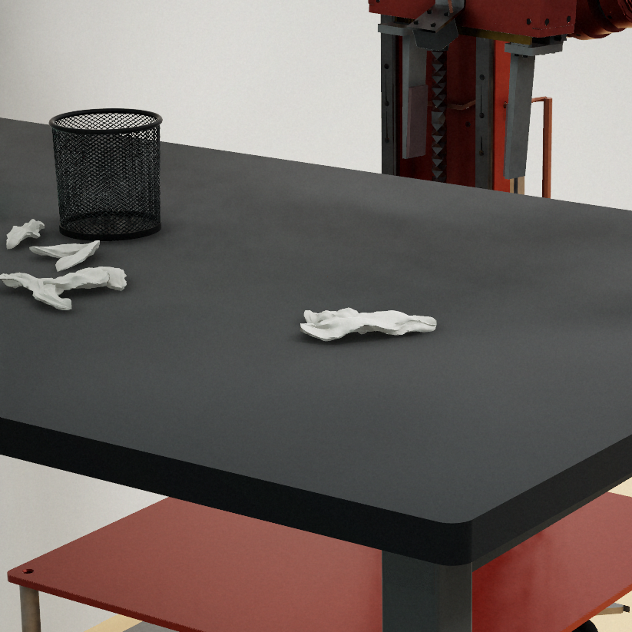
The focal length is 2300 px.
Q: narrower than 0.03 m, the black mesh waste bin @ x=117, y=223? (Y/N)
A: N
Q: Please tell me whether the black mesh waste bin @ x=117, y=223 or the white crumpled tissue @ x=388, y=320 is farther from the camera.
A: black mesh waste bin
